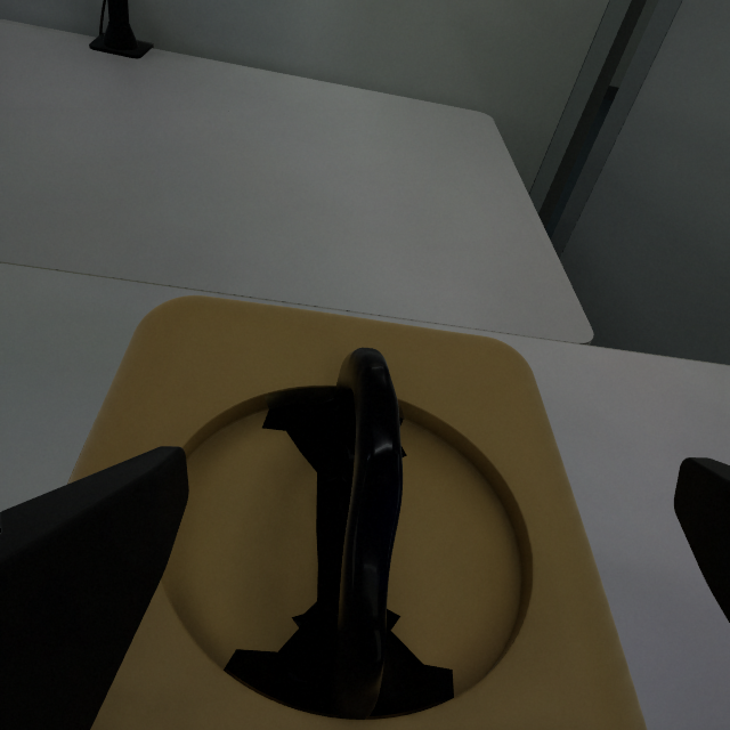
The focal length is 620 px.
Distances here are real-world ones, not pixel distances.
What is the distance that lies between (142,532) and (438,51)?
3.451ft

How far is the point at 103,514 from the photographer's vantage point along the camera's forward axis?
82 mm

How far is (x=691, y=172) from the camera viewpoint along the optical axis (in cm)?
100.7

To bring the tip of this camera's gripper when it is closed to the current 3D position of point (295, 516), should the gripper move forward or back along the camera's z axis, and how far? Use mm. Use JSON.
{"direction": "forward", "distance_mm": 85}

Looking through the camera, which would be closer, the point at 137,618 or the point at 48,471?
the point at 137,618

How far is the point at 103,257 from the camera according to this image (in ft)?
1.784

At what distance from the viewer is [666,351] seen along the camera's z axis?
1.143 metres

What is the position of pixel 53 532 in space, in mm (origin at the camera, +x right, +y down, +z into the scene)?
(-36, 19, 72)

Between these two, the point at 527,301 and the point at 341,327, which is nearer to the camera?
the point at 341,327

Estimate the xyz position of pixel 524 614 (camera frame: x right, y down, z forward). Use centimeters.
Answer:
(4.6, 7.2, 18.0)

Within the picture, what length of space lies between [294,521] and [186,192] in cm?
54.0

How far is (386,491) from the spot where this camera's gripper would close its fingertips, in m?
0.033

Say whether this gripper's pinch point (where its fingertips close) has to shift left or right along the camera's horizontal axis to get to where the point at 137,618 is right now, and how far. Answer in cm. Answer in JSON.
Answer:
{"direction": "left", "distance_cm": 4.5}

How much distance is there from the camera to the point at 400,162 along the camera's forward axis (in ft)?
2.679

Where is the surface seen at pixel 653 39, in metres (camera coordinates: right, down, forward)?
(0.453, -0.512, 0.978)

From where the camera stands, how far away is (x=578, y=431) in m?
0.497

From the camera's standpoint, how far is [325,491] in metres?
0.205

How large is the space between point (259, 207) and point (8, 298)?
26.8cm

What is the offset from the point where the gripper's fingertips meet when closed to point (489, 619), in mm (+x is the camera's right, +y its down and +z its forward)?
(25, 55, 73)

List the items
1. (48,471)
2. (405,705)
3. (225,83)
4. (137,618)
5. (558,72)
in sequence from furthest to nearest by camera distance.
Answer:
(558,72), (225,83), (48,471), (405,705), (137,618)

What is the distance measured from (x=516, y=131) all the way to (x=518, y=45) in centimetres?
14.1

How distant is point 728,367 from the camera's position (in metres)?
0.605

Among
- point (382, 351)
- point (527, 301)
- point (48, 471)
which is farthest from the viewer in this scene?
point (527, 301)

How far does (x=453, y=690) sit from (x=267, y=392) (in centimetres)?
11.1

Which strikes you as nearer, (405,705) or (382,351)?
(405,705)

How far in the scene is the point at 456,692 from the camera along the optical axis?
16.6 centimetres

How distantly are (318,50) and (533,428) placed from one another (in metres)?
0.924
